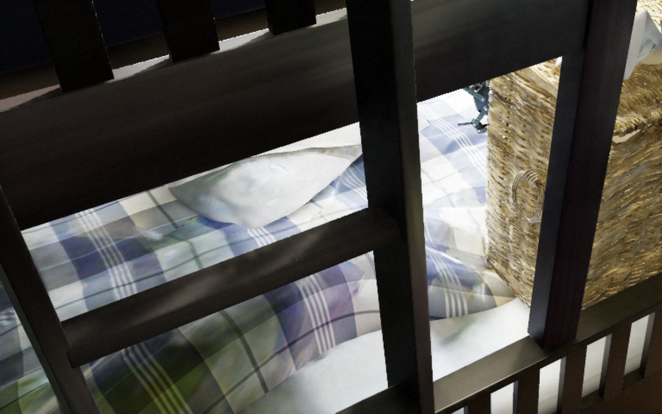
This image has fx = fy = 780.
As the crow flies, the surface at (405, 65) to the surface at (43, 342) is 0.40 m.
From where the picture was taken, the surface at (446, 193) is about 1.84 m away.
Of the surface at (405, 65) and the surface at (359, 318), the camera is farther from the surface at (359, 318).
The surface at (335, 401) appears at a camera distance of 1.42 m.
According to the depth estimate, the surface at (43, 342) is 0.67 m from the camera.
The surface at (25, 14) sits 0.73 m from the camera.
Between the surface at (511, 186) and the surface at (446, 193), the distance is 0.43 m.
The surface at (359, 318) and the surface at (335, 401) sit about 0.19 m from each other.
